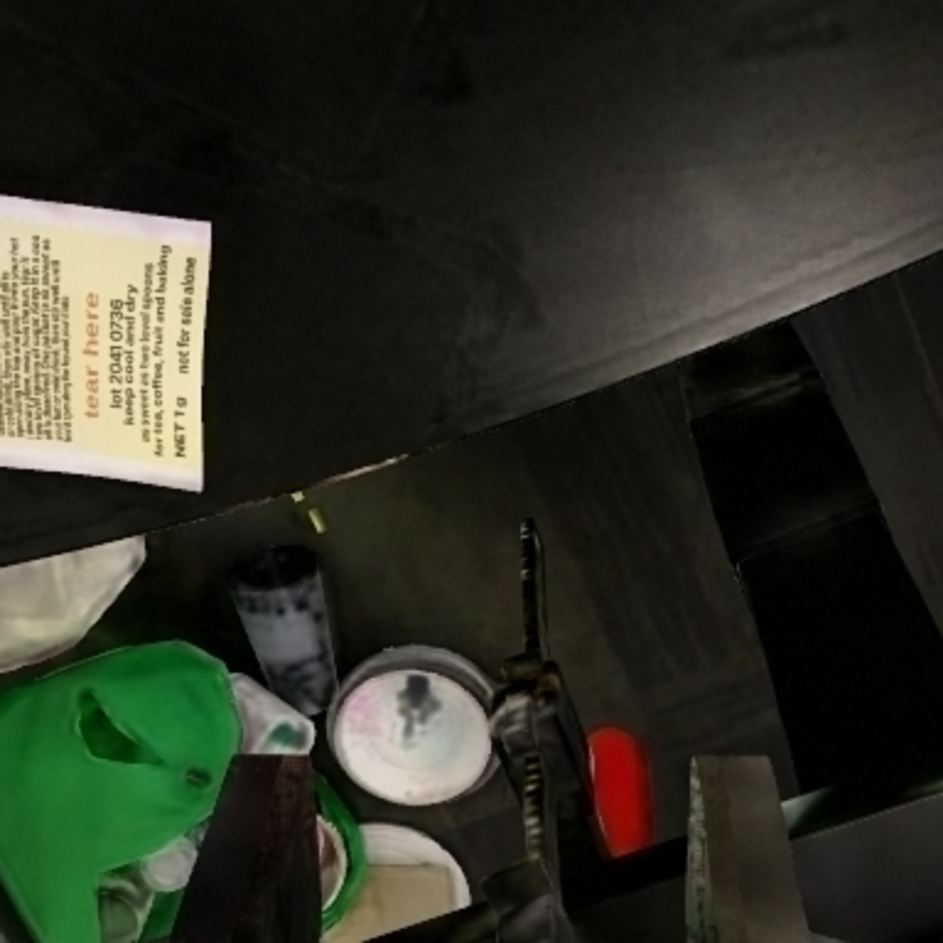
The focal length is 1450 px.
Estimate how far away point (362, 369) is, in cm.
29.0
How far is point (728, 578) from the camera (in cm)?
140.8
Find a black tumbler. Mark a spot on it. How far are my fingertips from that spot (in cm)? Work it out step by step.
Where the fingertips would meet: pixel (504, 829), depth ~ 14.7 cm
Black tumbler: pixel (298, 610), depth ~ 134.0 cm
Ahead = object depth - fingertip depth = 134.0 - 14.7 = 119.3 cm
Right of the fingertips ~ -22.3 cm
Down from the fingertips ~ 9.2 cm
Total distance = sqrt(ahead**2 + right**2 + down**2) = sqrt(119.3**2 + (-22.3)**2 + 9.2**2) = 121.7 cm
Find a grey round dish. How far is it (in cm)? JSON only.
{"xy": [406, 659], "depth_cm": 143.0}
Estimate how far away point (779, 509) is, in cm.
70.1
